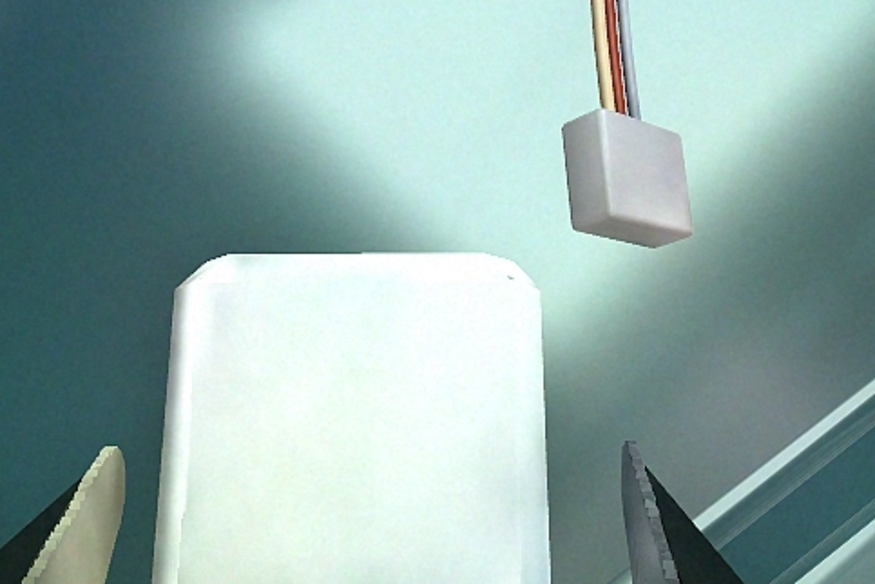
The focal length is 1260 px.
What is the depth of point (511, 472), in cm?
9.5
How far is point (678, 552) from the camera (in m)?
0.080
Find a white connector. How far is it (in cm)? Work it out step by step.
Pixel: (375, 452)
Edges: (161, 472), (546, 472)
Span in the image = 546 - 161 = 385 px
Real span: about 3.0 cm
Distance = focal length * real span / span in the image = 1260 * 3.0 / 385 = 9.8 cm
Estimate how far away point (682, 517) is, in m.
0.085
